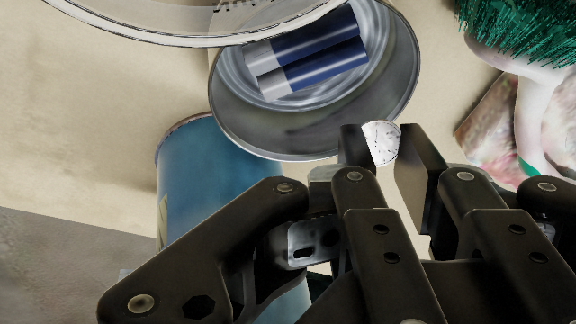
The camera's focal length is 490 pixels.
- From this vantage point, how far off is the point at (288, 305) in cm? No need to be exact.
- About 18cm
- how far between the point at (229, 82) and the point at (93, 51)
Give it in cm. No need to be exact.
- About 6cm
- Looking at this photo, is the point at (229, 82) or the point at (462, 204) farther from where the picture was taken?
- The point at (229, 82)
- From this vantage point, how far off is the point at (139, 280) in cm? No need to be exact.
- About 9cm
- Compare the point at (439, 62) with the point at (93, 51): which one is closer to the camera?
- The point at (93, 51)
